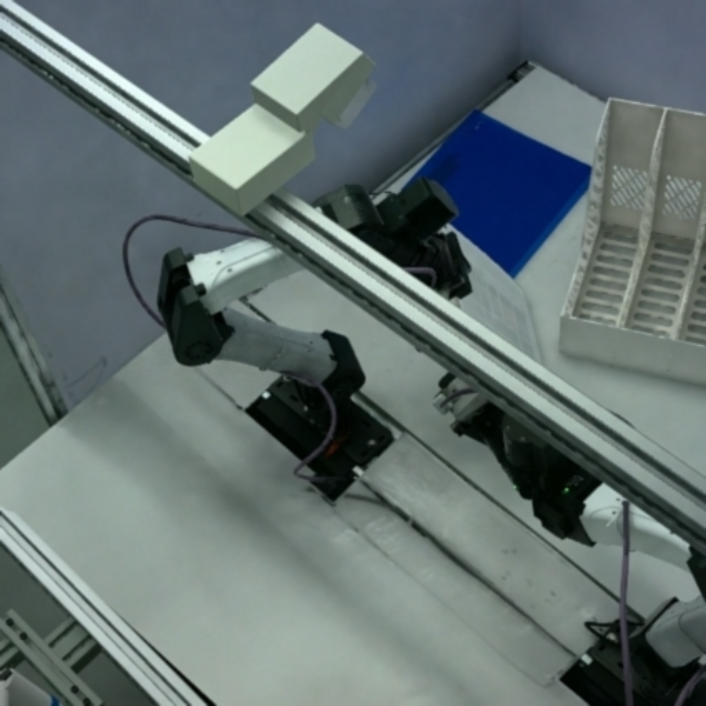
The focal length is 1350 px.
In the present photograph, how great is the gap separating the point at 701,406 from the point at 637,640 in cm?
46.9

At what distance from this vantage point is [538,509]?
155.6 cm

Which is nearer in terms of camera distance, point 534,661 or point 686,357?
point 534,661

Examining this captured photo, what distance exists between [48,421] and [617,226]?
3.077ft

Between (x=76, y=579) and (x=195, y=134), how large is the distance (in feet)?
3.280

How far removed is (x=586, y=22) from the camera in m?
2.250

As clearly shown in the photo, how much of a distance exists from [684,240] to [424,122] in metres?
0.496

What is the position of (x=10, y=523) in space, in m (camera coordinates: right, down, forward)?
(-0.492, 0.244, 1.937)

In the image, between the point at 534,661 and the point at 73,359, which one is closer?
the point at 534,661

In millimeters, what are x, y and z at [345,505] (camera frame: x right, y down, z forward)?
(-11, 214, 1896)

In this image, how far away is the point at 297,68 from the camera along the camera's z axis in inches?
38.41

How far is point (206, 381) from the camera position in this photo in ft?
6.690

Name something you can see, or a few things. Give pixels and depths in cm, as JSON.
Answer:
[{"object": "white file rack", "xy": [665, 145], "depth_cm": 197.8}]

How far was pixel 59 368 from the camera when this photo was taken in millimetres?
1956

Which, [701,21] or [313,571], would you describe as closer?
[313,571]

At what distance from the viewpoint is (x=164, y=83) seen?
5.887ft

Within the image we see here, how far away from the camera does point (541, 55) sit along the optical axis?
2394 millimetres

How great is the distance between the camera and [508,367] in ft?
2.911
